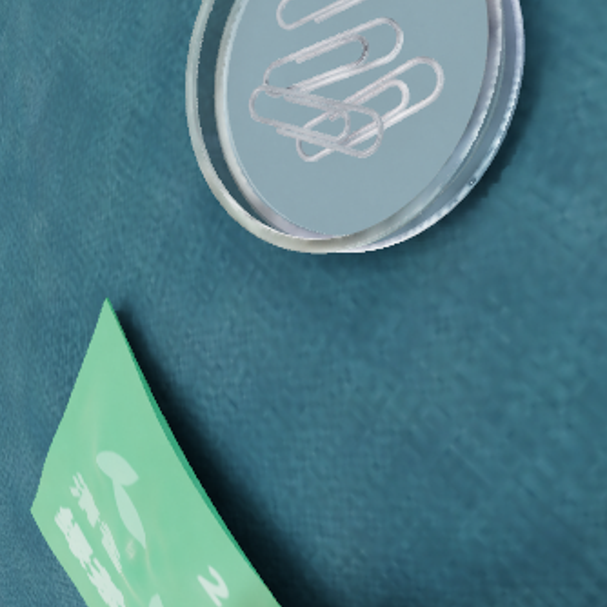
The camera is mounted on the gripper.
Identify the one closer to the camera: the spot at (146, 97) or the paper clip at (326, 9). Reply in plain English.
Pretty sure it's the paper clip at (326, 9).

What is the distance between the camera and the spot at (371, 340) in centimetres? Reply in plain English.
I'd say 9.9 centimeters.

Length of the straight line joining the spot at (602, 231) and the paper clip at (326, 9) in centimetres? Reply in plain English.
It's about 5.4 centimeters.

i need the depth for the spot at (602, 231)
Use centimetres. Reply in plain English.
It's about 7.5 centimeters away.

If I'm looking through this camera, how far away is the spot at (553, 164) in centimetres? Reply in plain English.
7.8 centimeters or so.

